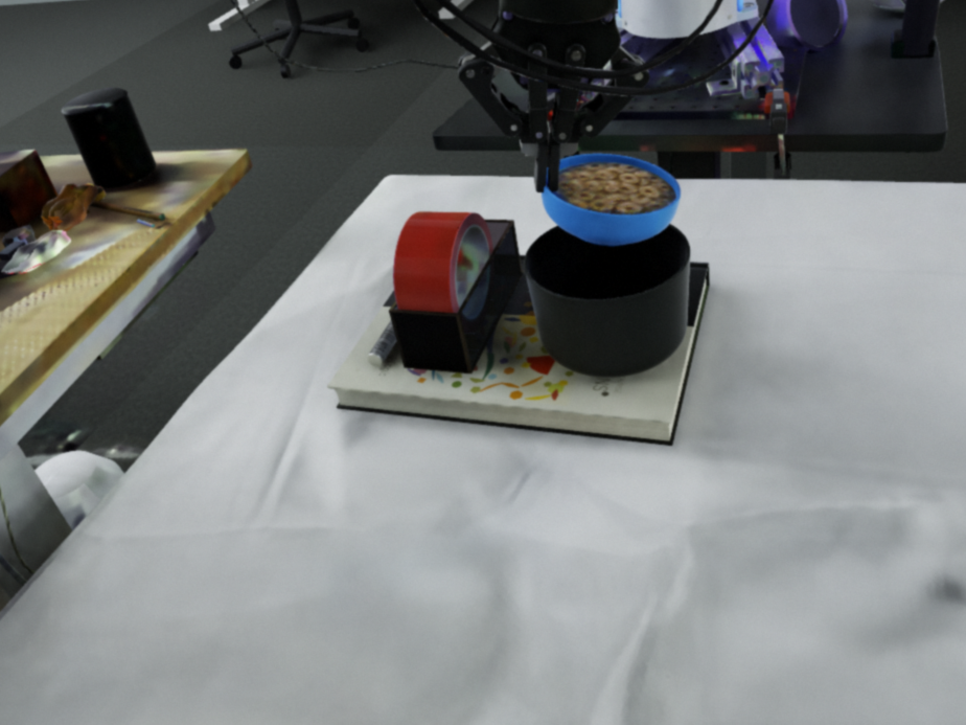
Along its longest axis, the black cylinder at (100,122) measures 11.6 cm.
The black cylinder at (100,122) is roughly 7.5 cm across.
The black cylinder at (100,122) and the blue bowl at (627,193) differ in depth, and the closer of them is the blue bowl.
